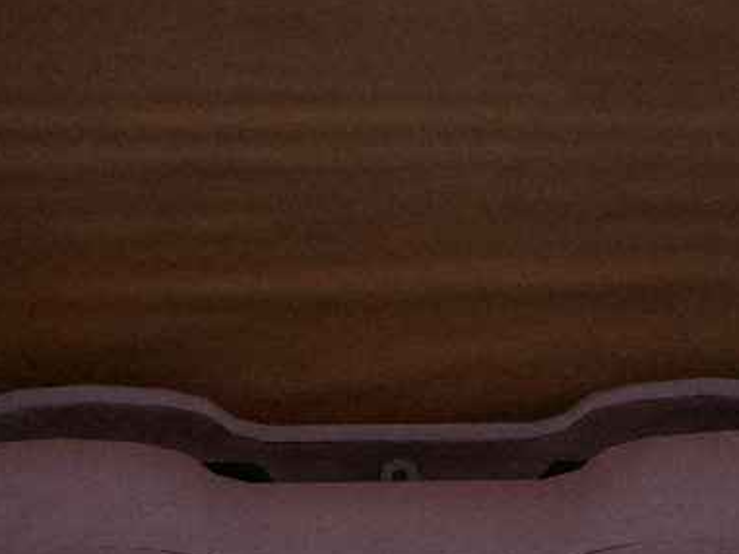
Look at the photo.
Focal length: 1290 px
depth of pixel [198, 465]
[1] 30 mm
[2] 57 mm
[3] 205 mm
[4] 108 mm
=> 4
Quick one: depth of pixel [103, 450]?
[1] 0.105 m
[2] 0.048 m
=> 1
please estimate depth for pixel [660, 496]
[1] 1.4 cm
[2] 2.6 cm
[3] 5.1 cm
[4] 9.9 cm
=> 4
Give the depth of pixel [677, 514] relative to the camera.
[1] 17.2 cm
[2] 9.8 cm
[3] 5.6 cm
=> 2
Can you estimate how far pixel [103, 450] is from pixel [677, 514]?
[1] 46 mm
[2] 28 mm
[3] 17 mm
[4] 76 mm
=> 1
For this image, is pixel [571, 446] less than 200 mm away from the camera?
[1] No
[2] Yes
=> 2
